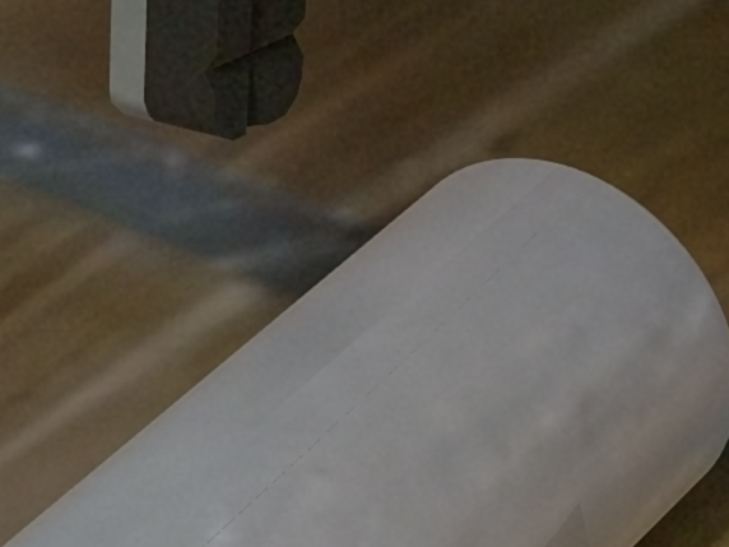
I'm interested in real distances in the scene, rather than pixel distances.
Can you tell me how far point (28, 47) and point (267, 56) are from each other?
12.4 cm

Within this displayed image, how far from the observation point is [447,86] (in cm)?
59.5

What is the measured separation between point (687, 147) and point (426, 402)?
13.6 centimetres

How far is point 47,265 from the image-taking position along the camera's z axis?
1.834ft

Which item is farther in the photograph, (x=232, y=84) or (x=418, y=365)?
(x=232, y=84)

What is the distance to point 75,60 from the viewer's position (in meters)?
0.606

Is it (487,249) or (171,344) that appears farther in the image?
(171,344)

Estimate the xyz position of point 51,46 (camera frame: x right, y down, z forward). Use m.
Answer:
(-0.044, -0.032, 0.610)

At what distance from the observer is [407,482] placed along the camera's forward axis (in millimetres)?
443

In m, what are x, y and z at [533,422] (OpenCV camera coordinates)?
(0.018, 0.016, 0.458)

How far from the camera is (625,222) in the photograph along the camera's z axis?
18.91 inches

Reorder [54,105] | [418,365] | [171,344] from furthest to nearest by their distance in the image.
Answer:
1. [54,105]
2. [171,344]
3. [418,365]

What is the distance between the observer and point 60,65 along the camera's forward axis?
605 millimetres

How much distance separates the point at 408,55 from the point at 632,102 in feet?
0.111

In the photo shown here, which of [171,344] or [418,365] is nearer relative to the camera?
[418,365]

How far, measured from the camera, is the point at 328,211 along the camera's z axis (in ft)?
1.864

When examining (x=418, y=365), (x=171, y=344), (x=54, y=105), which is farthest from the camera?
(x=54, y=105)

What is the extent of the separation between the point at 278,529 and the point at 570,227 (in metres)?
0.062

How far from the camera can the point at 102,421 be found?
52.7 centimetres

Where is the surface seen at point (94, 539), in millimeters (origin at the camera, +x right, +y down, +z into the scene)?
(-26, 26, 428)

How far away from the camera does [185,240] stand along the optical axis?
1.847ft

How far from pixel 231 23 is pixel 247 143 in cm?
10.3

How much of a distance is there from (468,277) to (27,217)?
0.116 metres
